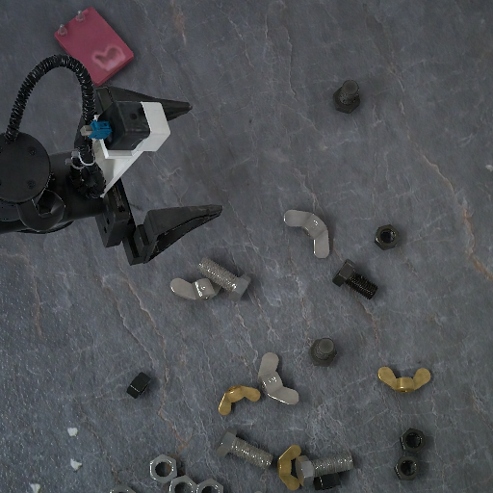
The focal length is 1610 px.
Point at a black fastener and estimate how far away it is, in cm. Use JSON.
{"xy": [413, 432], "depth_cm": 146.5}
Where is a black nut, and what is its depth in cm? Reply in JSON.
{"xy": [139, 384], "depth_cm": 145.3}
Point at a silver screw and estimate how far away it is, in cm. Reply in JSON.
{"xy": [230, 442], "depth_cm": 144.1}
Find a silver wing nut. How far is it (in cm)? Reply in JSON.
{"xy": [291, 397], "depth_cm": 146.1}
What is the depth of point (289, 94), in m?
1.550
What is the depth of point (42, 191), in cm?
126.0
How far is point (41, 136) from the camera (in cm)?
152.7
